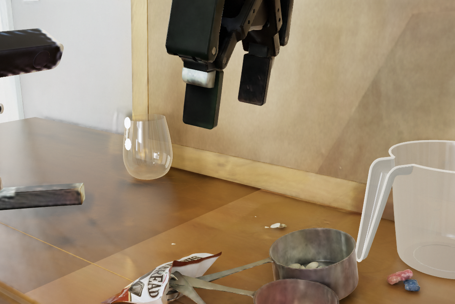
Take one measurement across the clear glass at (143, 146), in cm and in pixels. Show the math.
Real size ≈ 7.6 cm
Edges: (123, 146), (171, 146)
Size in pixels = 171 − 123 = 48 px
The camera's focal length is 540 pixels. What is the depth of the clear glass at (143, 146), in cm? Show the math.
Distance = focal length × real size / size in pixels = 540 × 7.6 / 48 = 85.5 cm
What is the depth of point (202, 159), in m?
0.889
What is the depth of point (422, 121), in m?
0.657
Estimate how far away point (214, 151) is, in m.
0.874
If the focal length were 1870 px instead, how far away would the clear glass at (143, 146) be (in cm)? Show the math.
Distance = focal length × real size / size in pixels = 1870 × 7.6 / 48 = 296.1 cm
